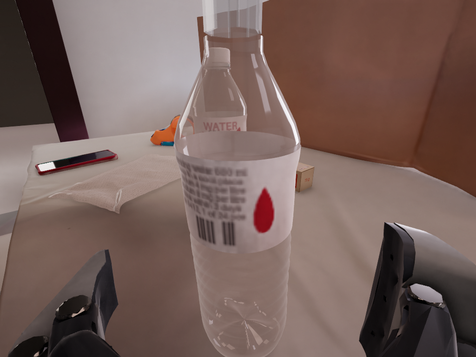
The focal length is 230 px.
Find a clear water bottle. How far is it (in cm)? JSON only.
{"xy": [254, 202], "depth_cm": 10.6}
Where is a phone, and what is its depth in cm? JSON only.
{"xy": [70, 163], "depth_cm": 55.1}
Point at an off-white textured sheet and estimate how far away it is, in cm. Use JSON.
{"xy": [153, 171], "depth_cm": 51.5}
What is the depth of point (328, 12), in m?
0.56
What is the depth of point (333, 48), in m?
0.57
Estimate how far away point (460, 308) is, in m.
0.06
